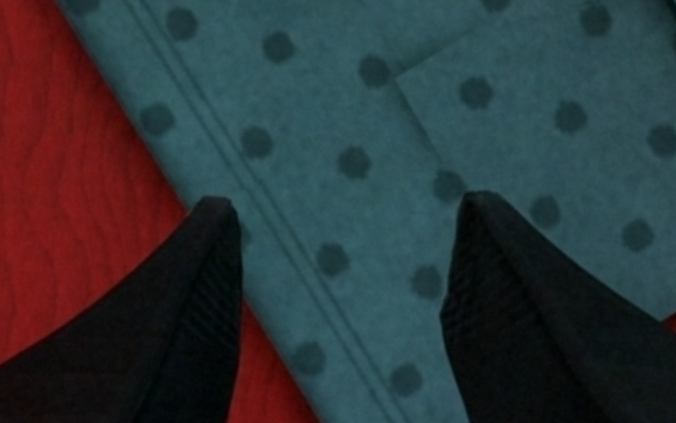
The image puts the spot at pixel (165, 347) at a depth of 0.077 m.
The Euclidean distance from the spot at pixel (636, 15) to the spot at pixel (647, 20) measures 0.003 m.
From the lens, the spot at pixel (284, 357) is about 0.212 m away.
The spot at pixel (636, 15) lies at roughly 0.217 m from the camera.
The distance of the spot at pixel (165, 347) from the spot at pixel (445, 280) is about 0.148 m.
